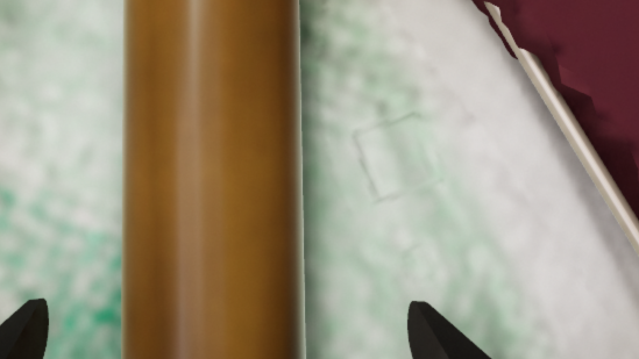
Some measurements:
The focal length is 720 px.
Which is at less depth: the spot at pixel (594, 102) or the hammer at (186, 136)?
hammer at (186, 136)
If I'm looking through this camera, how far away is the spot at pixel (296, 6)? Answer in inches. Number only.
4.1
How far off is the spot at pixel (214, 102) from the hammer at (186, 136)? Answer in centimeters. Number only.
0.6
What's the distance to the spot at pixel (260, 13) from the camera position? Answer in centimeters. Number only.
9.6
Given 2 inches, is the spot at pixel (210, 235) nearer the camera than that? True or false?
False
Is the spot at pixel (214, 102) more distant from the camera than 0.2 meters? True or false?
False
